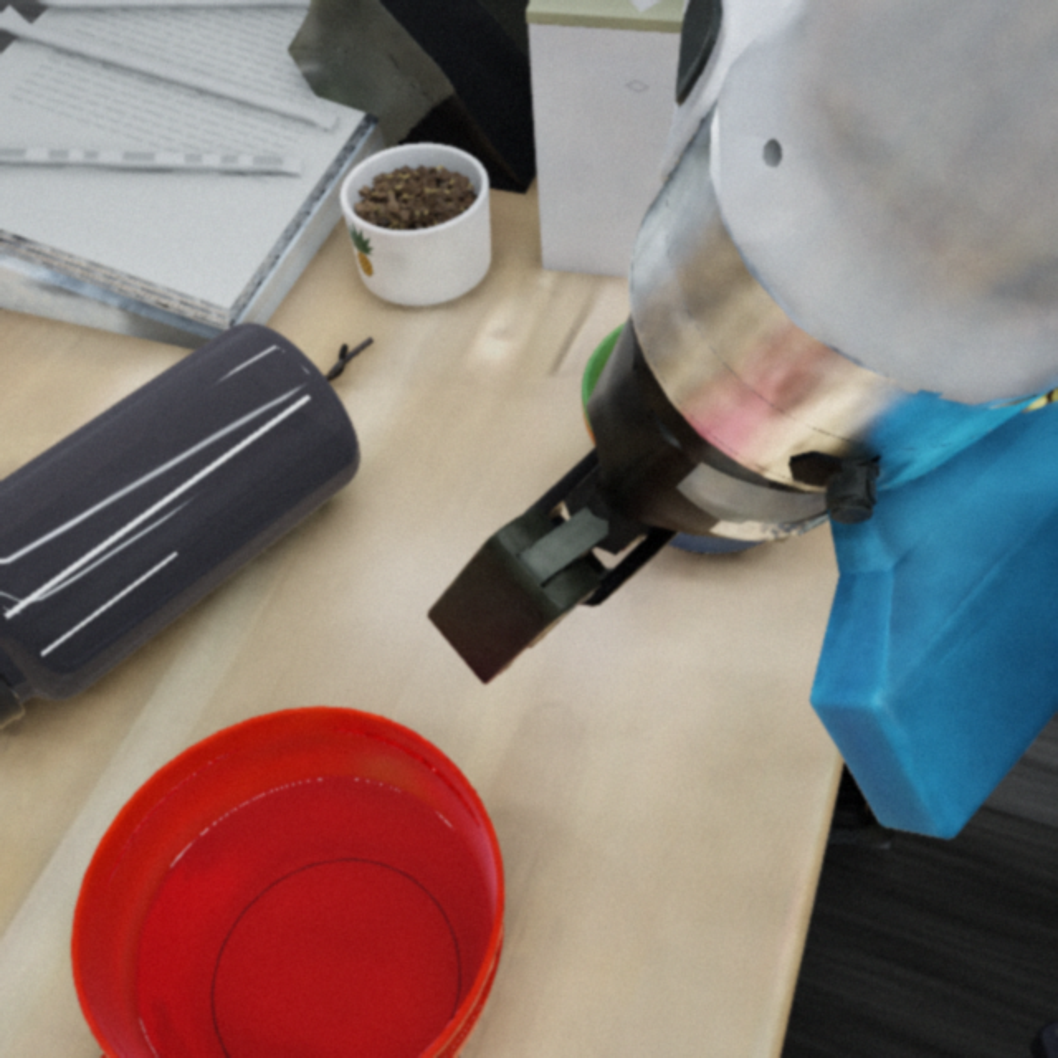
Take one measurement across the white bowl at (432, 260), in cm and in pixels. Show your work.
Real size ≈ 9.4 cm
Edges: (413, 144), (418, 305)
Apparent size = √((418 − 413)² + (305 − 144)²) = 161 px
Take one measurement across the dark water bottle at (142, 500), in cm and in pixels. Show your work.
Real size ≈ 8.8 cm
Edges: (83, 425), (213, 591)
Apparent size = √((213 − 83)² + (591 − 425)²) = 211 px
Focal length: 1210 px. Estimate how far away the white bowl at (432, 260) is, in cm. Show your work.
Distance = focal length × real size / apparent size = 1210 × 9.4 / 161 = 70.6 cm
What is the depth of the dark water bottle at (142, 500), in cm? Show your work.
Distance = focal length × real size / apparent size = 1210 × 8.8 / 211 = 50.5 cm
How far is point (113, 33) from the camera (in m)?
0.751
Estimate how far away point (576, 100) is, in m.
0.607
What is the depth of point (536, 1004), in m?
0.438
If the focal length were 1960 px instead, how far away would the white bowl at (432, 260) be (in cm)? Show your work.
Distance = focal length × real size / apparent size = 1960 × 9.4 / 161 = 114.4 cm
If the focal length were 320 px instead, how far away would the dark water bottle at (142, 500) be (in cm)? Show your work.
Distance = focal length × real size / apparent size = 320 × 8.8 / 211 = 13.3 cm
